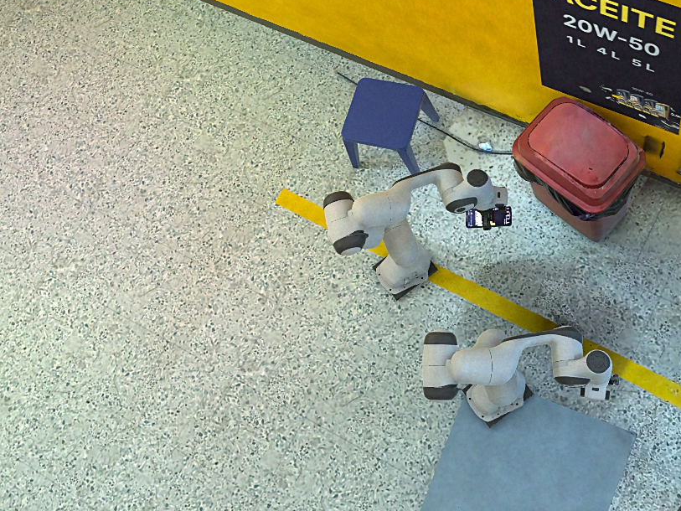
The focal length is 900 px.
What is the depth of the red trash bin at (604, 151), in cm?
310.3
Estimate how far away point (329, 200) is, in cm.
296.9
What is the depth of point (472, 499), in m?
3.202
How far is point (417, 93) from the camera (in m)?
3.556
